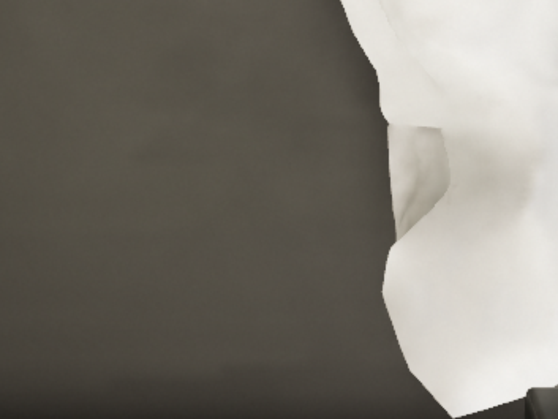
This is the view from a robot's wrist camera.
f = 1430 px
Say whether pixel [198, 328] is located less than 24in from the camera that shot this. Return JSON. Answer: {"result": true}
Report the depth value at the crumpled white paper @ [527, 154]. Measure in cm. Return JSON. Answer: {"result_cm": 29.3}
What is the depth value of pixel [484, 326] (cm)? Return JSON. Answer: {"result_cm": 29.8}
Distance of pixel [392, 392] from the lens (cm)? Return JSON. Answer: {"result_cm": 42.9}
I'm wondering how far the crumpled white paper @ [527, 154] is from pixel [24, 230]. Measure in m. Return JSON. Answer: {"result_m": 0.178}
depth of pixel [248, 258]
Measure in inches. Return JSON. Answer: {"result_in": 15.9}
